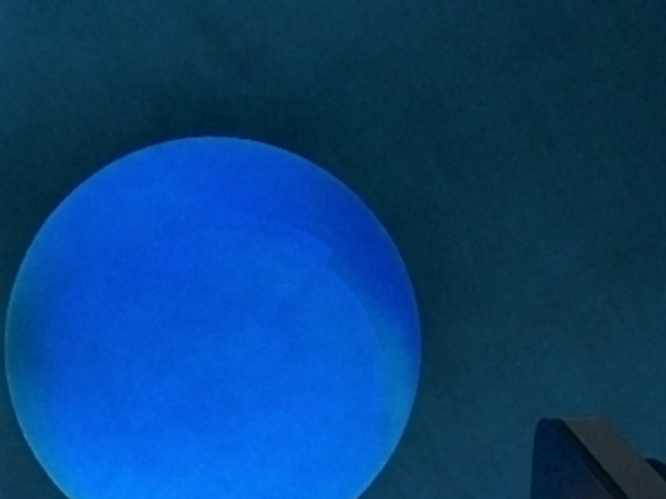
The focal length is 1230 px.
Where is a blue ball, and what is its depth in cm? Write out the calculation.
Position in the image: (244, 401)
Endpoints: (5, 346), (421, 346)
Size in pixels = 421 - 5 = 416 px
True size: about 6.0 cm
Depth = focal length * true size / size in pixels = 1230 * 6.0 / 416 = 17.7 cm
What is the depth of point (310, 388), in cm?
16.4
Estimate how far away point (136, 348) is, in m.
0.16
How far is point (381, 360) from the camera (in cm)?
17.1
